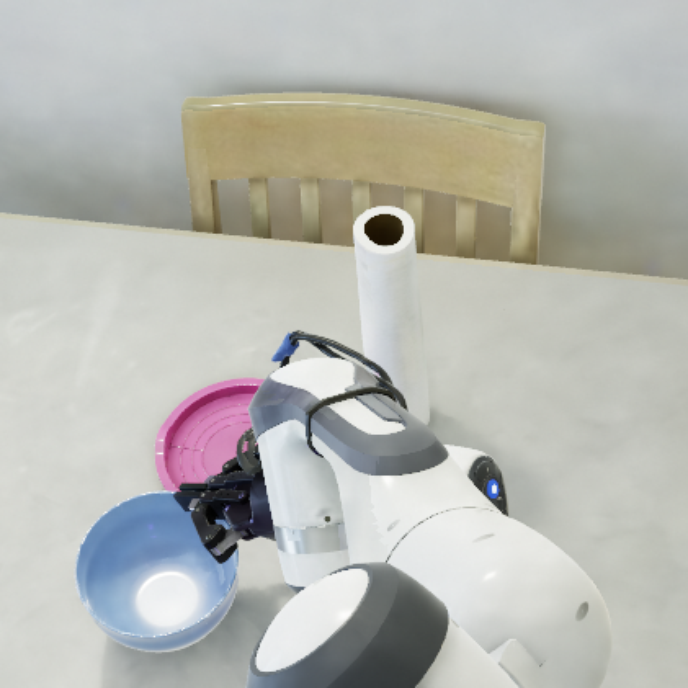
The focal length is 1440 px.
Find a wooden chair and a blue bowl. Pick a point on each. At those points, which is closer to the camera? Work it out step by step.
Wooden chair: pixel (309, 147), depth: about 167.2 cm
Blue bowl: pixel (134, 548), depth: about 137.3 cm
Compare the depths: 137.3 < 167.2
Closer: blue bowl
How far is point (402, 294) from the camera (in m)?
1.31
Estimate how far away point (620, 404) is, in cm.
145.5
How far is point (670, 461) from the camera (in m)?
1.40
